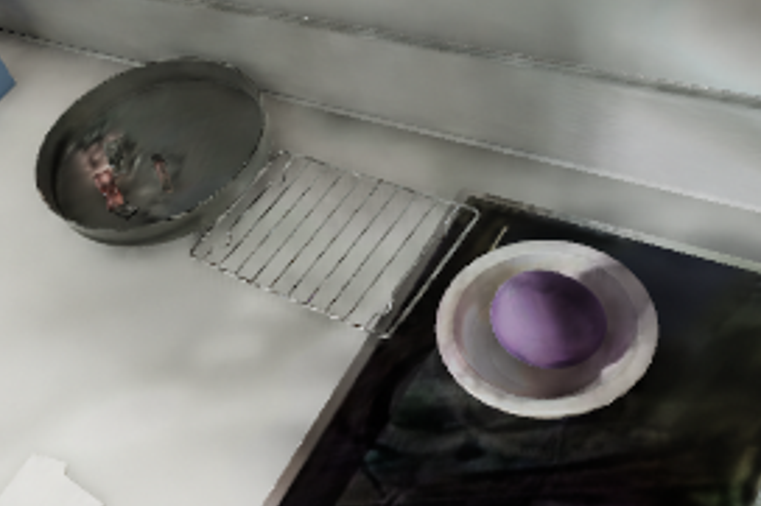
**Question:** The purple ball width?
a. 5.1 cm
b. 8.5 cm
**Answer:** b

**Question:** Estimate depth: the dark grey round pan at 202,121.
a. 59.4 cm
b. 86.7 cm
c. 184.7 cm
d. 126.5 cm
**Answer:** b

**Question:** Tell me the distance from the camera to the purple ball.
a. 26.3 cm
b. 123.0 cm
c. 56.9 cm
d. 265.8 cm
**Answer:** c

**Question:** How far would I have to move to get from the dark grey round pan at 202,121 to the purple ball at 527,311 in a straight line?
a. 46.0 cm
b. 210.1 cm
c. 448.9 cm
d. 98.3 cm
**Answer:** a

